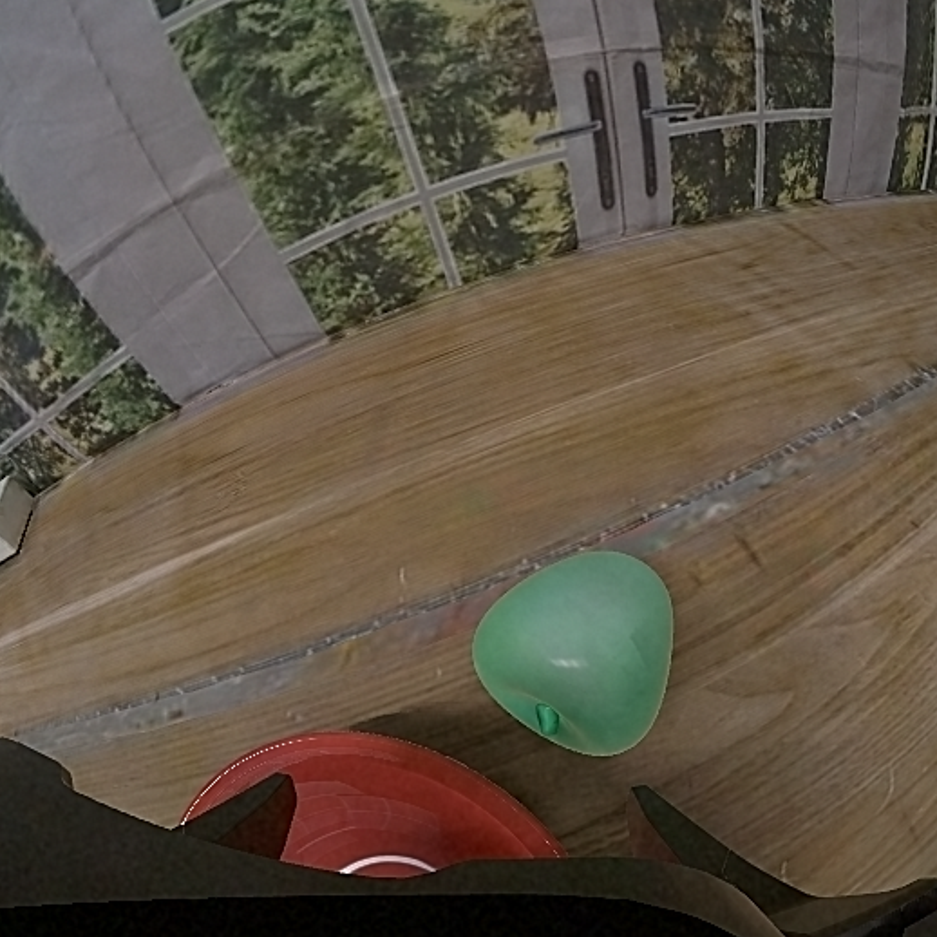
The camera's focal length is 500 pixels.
**Question:** how much do we shift the wrist sideways to center the fingers on the green apple
Answer in inches.
**Answer:** 1.6 right

**Question:** The gripper should point straight at the spot at (594, 454). How far must it move in each in-plane direction, in inches?
**Answer:** 2.4 right; 3.1 up

**Question:** How far to go forward till I'm level with the green apple, in inches?
**Answer:** 1.2

**Question:** Is the arm lined up on the spot at (532, 726), give or take 0.5 inches?
**Answer:** Nope

**Question:** In the end effector's frame, what's the up/down move from the current aim to the green apple, in inches?
**Answer:** 0.8 up

**Question:** Along the tool's pointing axis, how far past the tip is the spot at (29, 199), in inches?
**Answer:** 4.4

**Question:** Operator here: in the gripper camera, should I jog up or down to aim at the spot at (29, 199)?
**Answer:** up

**Question:** camera to the spot at (594, 454) distance pls
Answer in inches.
**Answer:** 10.5

